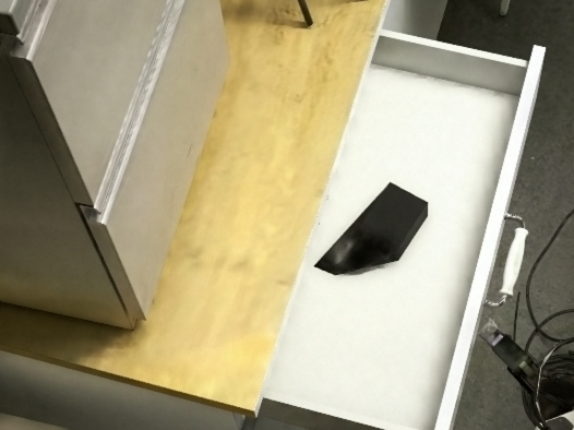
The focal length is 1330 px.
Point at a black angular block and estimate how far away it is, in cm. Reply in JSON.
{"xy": [373, 235], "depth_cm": 180.1}
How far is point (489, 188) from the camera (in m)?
1.876
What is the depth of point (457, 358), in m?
1.655
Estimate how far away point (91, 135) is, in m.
1.282
